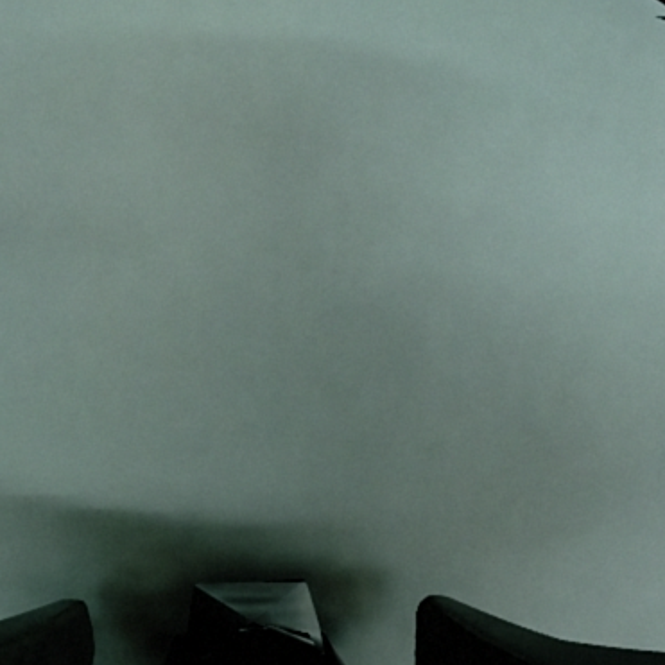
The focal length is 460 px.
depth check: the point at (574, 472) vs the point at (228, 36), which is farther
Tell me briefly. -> The point at (574, 472) is further.
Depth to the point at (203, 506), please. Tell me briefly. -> Maybe 7.8 cm.
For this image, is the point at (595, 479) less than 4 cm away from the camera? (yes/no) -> No.
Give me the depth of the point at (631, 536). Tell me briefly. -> 11.0 cm, roughly.
